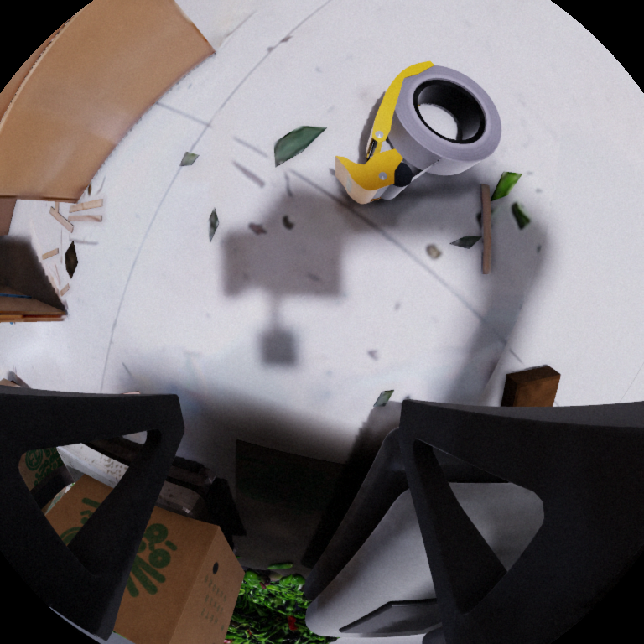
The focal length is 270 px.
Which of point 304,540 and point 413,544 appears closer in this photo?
point 413,544

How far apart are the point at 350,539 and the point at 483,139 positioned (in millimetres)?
459

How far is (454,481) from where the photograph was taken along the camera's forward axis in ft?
0.705

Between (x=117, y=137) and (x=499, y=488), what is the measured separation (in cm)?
60.1

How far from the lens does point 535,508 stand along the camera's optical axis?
0.511 feet

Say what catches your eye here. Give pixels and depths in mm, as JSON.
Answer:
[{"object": "yellow tape dispenser", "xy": [408, 95], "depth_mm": 171}, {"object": "cardboard offcut", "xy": [485, 264], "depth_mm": 251}, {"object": "dark green scrap", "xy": [302, 141], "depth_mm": 236}]

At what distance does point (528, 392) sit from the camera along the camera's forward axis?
25.4 cm

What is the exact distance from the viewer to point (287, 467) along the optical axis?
0.349 metres

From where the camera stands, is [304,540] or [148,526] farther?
[304,540]

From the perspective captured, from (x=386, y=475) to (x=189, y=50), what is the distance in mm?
520

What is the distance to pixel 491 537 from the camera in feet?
0.467

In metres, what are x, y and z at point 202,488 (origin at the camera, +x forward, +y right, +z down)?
(0.332, -0.181, 0.253)

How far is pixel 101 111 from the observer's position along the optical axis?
0.567 ft

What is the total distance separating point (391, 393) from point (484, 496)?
0.158 metres

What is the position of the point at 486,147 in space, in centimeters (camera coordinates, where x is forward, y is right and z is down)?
(17.8, 14.8, -15.7)

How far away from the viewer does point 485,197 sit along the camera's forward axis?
0.759 feet

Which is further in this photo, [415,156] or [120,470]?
[120,470]

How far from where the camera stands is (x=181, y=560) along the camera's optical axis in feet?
0.694
